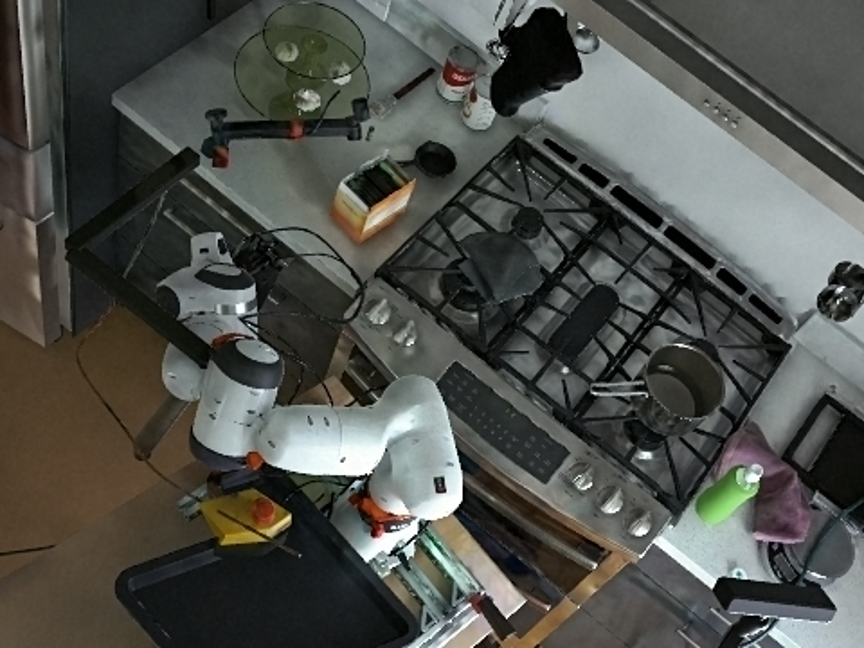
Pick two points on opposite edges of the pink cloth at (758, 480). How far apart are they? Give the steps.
Actual size ≈ 24.4 cm
Edges: (728, 439), (802, 541)
Apparent size = √((802 - 728)² + (541 - 439)²) = 126 px
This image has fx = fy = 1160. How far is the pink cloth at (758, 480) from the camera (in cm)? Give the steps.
Distance = focal length × actual size / apparent size = 1160 × 24.4 / 126 = 224.6 cm
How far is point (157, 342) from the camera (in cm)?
316.0
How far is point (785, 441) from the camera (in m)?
2.468
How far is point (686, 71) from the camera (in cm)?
175.1
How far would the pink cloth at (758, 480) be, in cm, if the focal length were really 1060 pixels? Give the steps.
Distance = focal length × actual size / apparent size = 1060 × 24.4 / 126 = 205.3 cm
